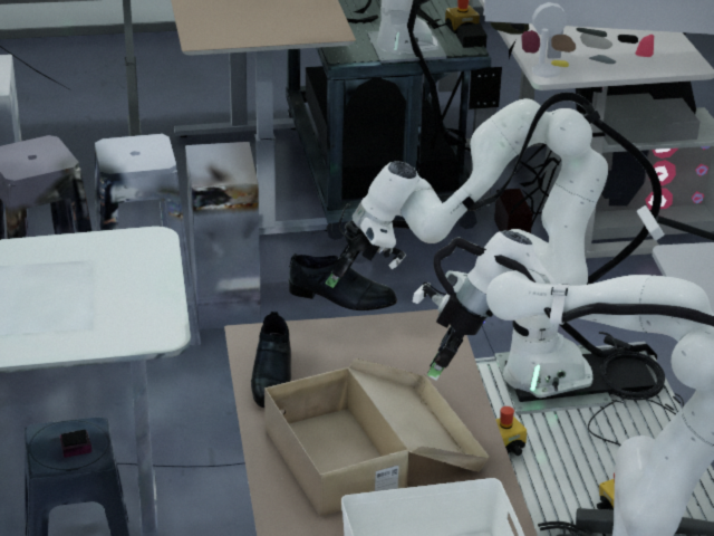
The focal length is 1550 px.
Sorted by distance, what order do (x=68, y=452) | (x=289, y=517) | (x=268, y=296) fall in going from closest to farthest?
(x=289, y=517), (x=68, y=452), (x=268, y=296)

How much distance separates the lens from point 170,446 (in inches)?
192.00

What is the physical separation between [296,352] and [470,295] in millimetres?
795

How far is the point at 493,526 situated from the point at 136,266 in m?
1.327

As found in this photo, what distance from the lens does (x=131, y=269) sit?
4.087 m

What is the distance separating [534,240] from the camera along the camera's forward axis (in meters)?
3.732

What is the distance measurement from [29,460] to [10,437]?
0.771 meters

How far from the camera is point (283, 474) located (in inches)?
135.39

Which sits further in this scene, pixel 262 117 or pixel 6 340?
pixel 262 117

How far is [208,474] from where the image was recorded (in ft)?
15.638

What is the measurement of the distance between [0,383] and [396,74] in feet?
5.807

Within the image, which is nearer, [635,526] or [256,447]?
[635,526]

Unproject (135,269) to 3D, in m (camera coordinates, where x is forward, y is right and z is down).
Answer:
(4.088, -0.585, 0.004)

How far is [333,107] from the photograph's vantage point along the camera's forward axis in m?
5.612

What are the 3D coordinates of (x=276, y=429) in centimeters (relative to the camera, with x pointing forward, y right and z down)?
(348.9, -18.2, 36.4)

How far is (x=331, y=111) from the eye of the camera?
5617 mm

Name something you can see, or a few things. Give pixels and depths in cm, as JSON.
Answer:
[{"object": "dark grey bar", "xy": [588, 516], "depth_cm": 345.2}, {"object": "black shoe", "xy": [367, 293], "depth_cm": 376.2}, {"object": "brown cardboard shoe box", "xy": [325, 436], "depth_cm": 355.0}]

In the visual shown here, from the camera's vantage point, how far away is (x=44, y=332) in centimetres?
383.9
